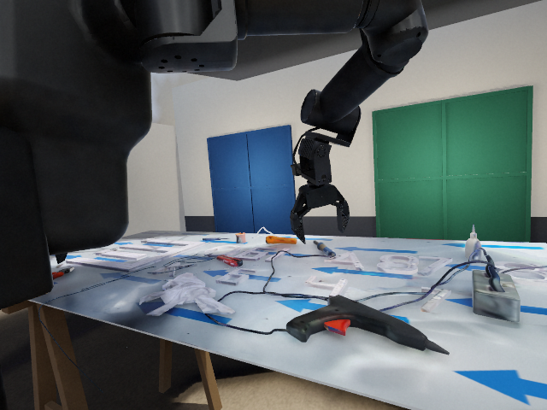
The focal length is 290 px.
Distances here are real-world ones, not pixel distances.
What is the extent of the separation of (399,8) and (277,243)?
0.932 meters

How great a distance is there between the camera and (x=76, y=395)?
1.028 m

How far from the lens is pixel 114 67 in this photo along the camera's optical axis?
0.370 m

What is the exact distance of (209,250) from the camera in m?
1.133

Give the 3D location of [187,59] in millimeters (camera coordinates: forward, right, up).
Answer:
(326, -97, 165)

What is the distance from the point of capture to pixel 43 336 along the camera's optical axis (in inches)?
42.37

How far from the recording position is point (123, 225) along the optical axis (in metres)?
0.423

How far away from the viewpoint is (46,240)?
33.5 centimetres

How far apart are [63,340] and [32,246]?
0.964 m

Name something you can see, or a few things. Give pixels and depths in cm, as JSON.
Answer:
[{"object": "white cloth", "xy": [177, 287], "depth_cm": 74.3}, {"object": "gray power strip", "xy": [502, 309], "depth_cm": 50.8}, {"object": "black glue gun", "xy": [338, 320], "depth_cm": 51.6}]

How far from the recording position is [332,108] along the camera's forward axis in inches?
23.24

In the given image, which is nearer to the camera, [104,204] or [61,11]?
[61,11]

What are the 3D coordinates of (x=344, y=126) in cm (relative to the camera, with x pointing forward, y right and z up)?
(65.0, 16.1, 17.6)

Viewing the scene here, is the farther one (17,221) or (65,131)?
(65,131)

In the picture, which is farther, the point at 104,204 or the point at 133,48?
the point at 104,204

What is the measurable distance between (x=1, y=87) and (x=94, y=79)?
0.093 metres

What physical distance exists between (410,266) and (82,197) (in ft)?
2.517

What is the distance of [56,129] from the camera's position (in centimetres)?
33.3
